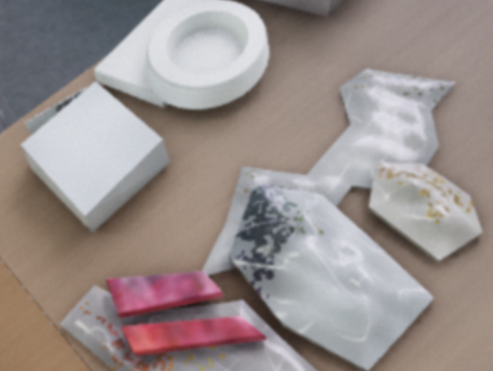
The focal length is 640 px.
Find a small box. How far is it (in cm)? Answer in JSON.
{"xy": [88, 156], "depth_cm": 51.0}
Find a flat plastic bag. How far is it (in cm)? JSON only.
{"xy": [405, 118], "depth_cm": 51.7}
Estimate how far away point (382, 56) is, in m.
0.561
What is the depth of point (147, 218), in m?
0.518
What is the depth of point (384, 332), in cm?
43.3
